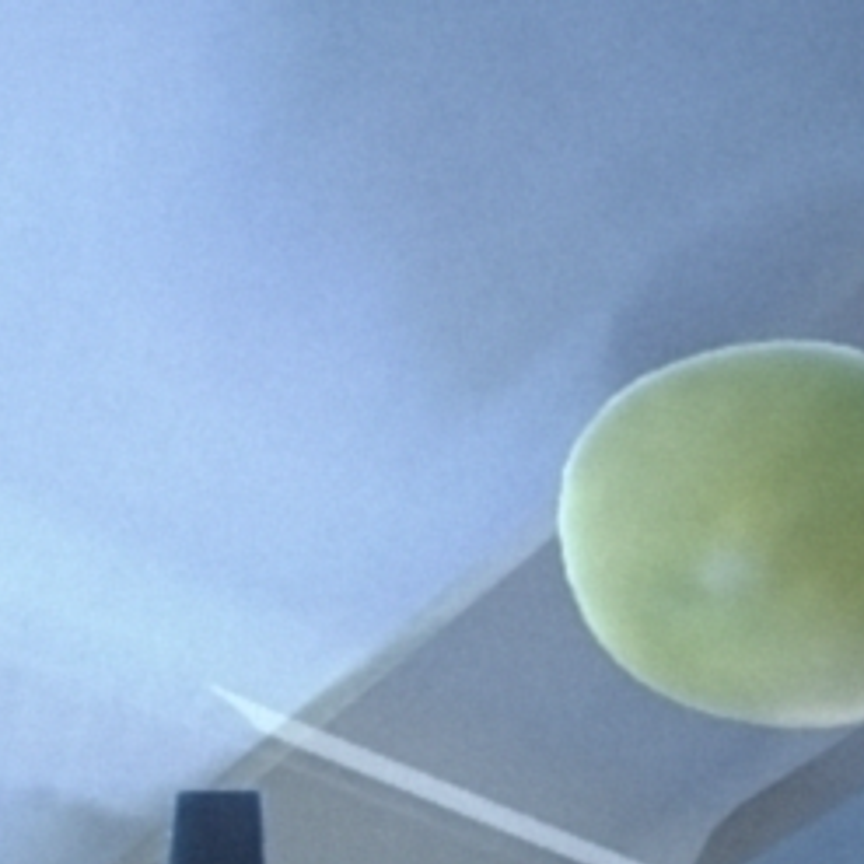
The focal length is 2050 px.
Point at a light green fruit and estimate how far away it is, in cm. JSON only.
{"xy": [820, 533], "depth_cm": 17.5}
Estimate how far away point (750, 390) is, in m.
0.179
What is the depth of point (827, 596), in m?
0.177
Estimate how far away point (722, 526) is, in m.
0.176
